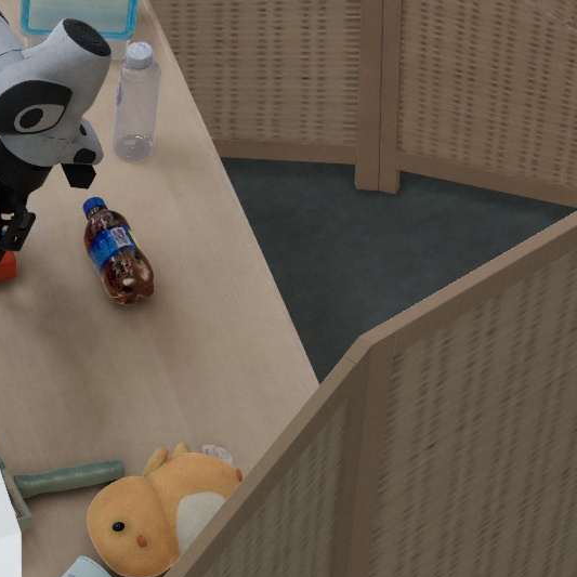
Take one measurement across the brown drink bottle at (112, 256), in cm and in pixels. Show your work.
Physical span ≈ 6.4 cm
Endpoints: (94, 266), (138, 243)
Span in the image = sqrt((138 - 94)^2 + (266 - 243)^2) = 50 px
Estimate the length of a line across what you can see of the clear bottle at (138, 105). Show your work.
Physical span ≈ 5.4 cm
Endpoints: (115, 103), (157, 107)
Span in the image = sqrt((157 - 115)^2 + (107 - 103)^2) = 42 px
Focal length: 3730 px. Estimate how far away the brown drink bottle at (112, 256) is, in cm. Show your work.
Distance from the camera = focal length * physical span / span in the image = 3730 * 6.4 / 50 = 477.4 cm
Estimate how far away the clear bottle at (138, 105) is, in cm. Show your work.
Distance from the camera = focal length * physical span / span in the image = 3730 * 5.4 / 42 = 479.6 cm
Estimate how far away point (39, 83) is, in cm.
442.4
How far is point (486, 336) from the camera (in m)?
3.527
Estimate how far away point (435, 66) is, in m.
5.645
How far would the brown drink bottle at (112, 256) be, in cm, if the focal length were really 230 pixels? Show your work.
Distance from the camera = focal length * physical span / span in the image = 230 * 6.4 / 50 = 29.4 cm
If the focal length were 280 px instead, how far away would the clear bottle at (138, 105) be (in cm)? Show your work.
Distance from the camera = focal length * physical span / span in the image = 280 * 5.4 / 42 = 36.0 cm
